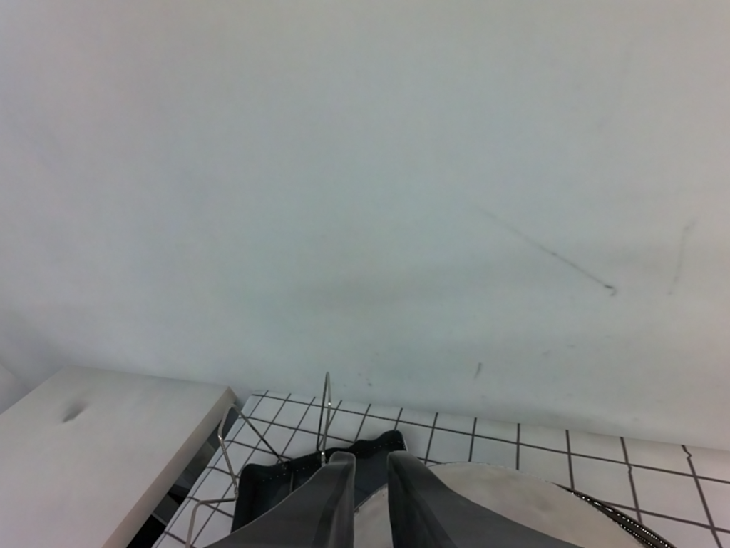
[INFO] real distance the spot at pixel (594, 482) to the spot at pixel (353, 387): 11 inches.
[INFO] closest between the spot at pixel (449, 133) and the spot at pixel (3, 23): The spot at pixel (449, 133).
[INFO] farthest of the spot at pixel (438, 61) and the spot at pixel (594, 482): The spot at pixel (594, 482).
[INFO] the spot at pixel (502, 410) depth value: 15 inches.
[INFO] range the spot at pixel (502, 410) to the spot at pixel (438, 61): 14 inches.
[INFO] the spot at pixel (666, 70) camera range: 7 inches.
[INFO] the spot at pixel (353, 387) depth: 18 inches.
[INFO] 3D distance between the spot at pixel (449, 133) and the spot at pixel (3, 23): 17 inches.
